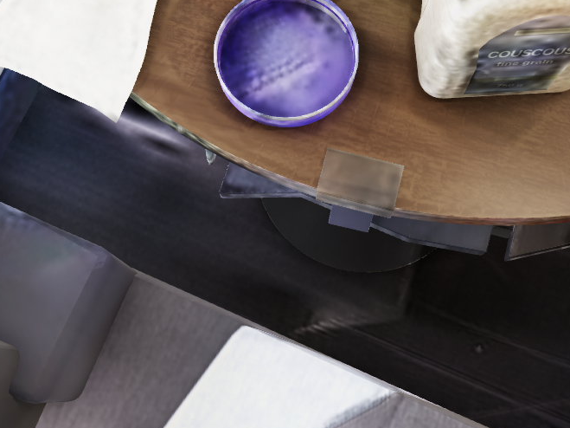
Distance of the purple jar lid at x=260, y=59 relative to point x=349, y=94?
6.3 cm
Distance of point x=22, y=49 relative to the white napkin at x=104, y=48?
6.4 cm
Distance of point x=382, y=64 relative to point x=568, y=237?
51.3 cm
